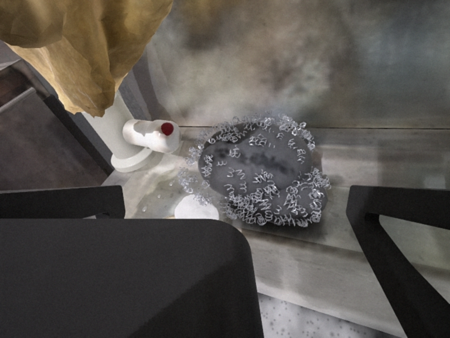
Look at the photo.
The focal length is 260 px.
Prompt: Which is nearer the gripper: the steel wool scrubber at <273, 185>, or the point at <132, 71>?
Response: the steel wool scrubber

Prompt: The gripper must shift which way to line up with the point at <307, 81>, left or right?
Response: The answer is right.

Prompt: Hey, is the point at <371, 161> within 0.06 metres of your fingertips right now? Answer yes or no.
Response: no

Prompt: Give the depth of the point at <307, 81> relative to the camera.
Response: Somewhere near 0.190 metres.

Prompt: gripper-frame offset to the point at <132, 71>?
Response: Shift 0.094 metres left, 0.057 metres up and 0.163 metres forward.

